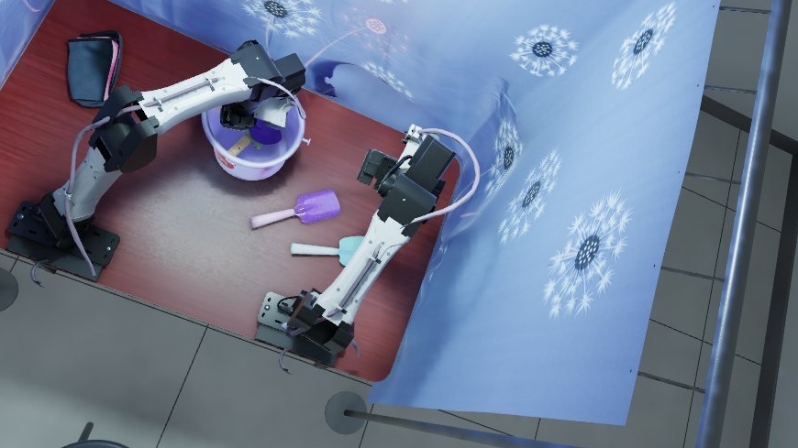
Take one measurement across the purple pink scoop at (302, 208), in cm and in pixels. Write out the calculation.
Physical span ≈ 20.7 cm
Opposite edges: (249, 220), (338, 201)
Span in pixels = √((338 − 249)² + (220 − 201)²) = 91 px
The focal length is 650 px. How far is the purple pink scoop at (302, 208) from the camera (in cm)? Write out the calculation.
Distance = focal length × physical span ÷ span in pixels = 650 × 20.7 ÷ 91 = 147.9 cm
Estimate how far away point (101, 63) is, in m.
1.407
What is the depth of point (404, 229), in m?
0.956
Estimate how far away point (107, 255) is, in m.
1.325
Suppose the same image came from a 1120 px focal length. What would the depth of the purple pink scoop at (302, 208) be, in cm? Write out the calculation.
Distance = focal length × physical span ÷ span in pixels = 1120 × 20.7 ÷ 91 = 254.8 cm
